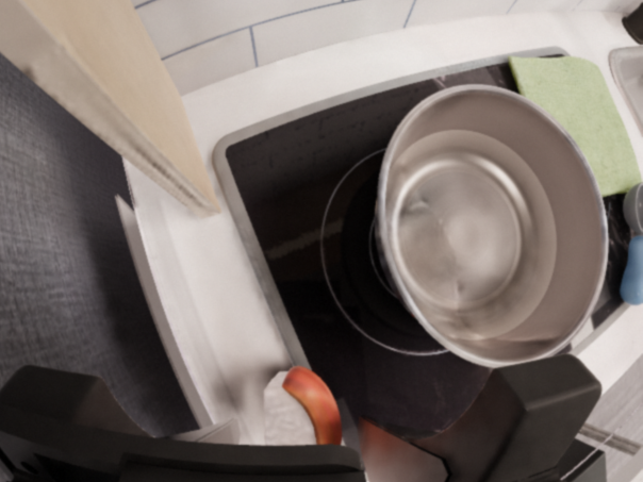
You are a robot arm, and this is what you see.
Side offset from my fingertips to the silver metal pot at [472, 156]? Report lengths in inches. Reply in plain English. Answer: The lateral move that lines the hand up with the silver metal pot at [472, 156] is 3.8 in to the right.
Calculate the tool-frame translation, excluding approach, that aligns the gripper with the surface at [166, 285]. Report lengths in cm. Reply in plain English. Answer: To line the gripper up with the surface at [166, 285] in its own frame, it should move 6.5 cm to the left and 5.0 cm up.
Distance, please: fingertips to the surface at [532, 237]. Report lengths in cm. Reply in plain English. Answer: The surface at [532, 237] is located 15.7 cm from the end effector's fingertips.
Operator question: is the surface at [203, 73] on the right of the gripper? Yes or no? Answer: No.
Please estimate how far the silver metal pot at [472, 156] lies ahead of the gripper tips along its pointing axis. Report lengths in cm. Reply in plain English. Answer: The approach-axis offset between the TCP and the silver metal pot at [472, 156] is 7.0 cm.
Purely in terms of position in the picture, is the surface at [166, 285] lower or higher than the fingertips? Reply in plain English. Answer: In the picture, the surface at [166, 285] appears higher than the fingertips.
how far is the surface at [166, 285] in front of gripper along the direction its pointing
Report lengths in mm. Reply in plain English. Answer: The gripper's remaining advance to be level with the surface at [166, 285] is 43 mm.
